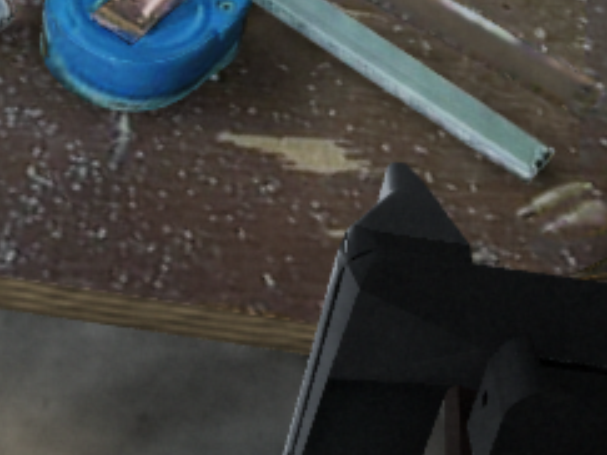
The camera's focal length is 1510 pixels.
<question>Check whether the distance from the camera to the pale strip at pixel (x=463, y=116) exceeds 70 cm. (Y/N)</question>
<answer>N</answer>
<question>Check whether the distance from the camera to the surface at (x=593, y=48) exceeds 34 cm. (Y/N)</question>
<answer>Y</answer>
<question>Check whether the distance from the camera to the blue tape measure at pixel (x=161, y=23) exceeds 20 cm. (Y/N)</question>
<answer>Y</answer>
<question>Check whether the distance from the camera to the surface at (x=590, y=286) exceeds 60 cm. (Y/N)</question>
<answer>N</answer>
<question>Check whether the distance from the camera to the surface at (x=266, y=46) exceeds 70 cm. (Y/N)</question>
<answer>N</answer>
